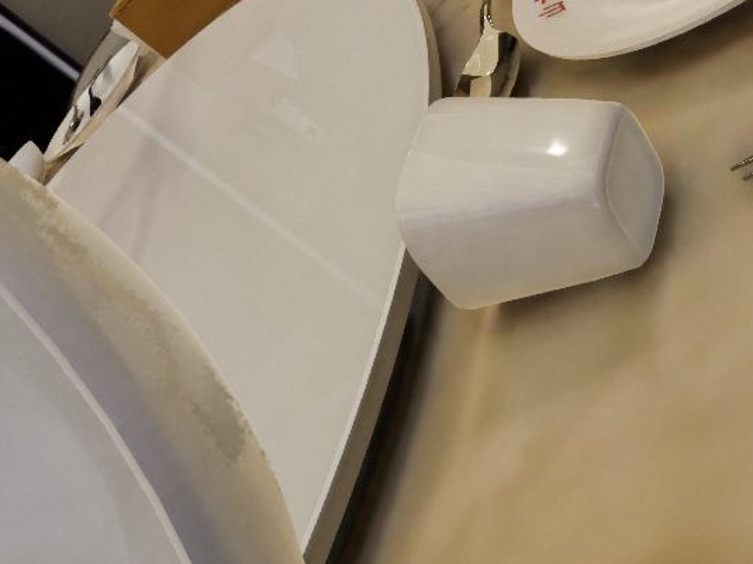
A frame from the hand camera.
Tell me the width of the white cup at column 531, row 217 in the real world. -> 0.087 meters
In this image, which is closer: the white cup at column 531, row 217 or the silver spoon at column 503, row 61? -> the white cup
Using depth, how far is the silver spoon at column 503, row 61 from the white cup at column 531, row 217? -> 0.182 meters
